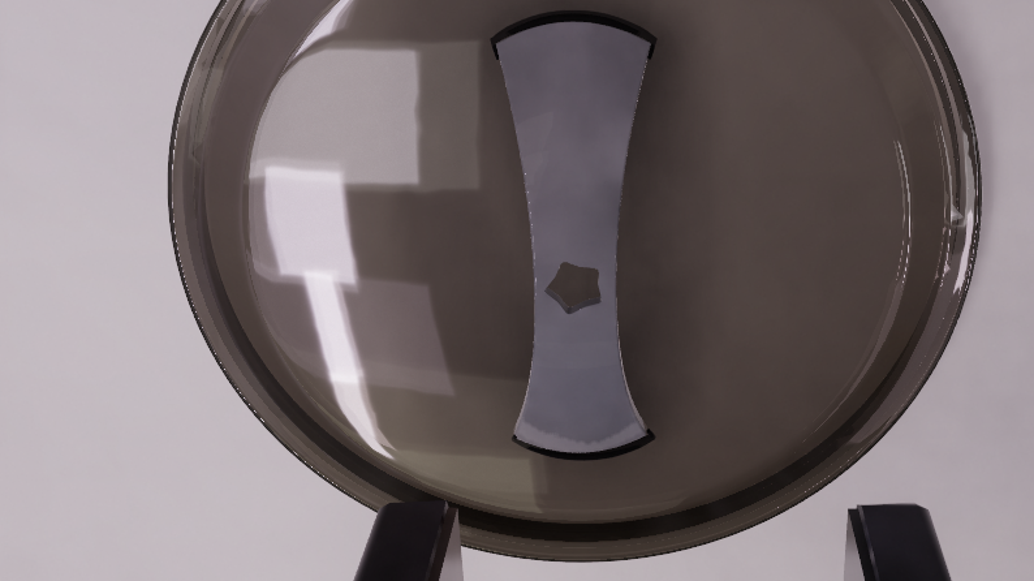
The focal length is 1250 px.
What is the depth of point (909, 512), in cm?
11.0
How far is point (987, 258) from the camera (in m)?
0.186
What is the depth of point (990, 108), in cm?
17.6
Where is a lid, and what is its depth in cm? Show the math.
Pixel: (468, 97)
Edges: (168, 194), (981, 194)
Apparent size = 981 - 168 = 813 px
Actual size ~ 11.1 cm
Depth = focal length * actual size / apparent size = 1250 * 11.1 / 813 = 17.1 cm
